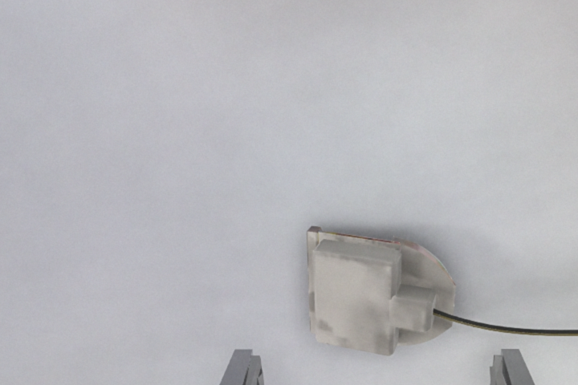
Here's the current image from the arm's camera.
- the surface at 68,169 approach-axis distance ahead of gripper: 1.3 inches
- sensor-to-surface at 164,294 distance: 7.3 inches
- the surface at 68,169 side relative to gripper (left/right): left
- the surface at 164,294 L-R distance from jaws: 2.5 inches left
